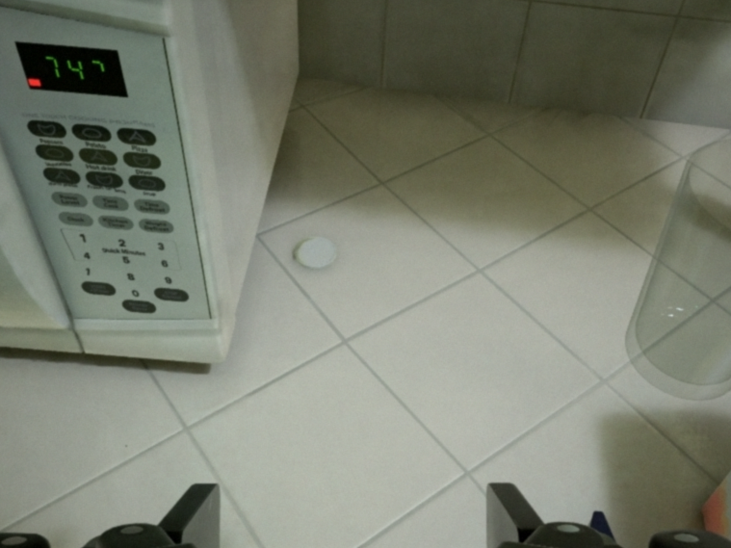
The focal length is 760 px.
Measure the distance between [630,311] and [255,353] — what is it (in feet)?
0.79

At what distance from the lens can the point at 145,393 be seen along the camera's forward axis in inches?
16.95

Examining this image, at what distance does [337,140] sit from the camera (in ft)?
1.96

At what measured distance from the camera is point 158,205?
0.33 metres

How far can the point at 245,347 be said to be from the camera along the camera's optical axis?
17.94 inches

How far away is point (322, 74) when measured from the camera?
0.65 m

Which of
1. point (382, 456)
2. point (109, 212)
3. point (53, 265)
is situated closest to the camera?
point (109, 212)

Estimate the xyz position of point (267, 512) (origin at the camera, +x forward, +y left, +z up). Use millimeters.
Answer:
(385, 50, -122)

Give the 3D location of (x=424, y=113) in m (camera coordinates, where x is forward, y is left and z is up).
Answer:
(0.627, -0.049, 0.133)

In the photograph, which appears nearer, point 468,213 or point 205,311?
point 205,311

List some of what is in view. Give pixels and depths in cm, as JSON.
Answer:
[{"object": "small white cap", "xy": [317, 250], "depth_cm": 50.9}]

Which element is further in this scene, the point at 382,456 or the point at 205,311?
the point at 382,456

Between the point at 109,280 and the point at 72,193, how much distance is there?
57 mm

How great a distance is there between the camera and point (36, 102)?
297 mm

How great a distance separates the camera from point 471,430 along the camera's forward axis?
423mm

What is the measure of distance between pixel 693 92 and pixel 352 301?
1.126 feet

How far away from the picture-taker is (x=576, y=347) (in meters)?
0.47

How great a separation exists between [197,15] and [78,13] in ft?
0.16
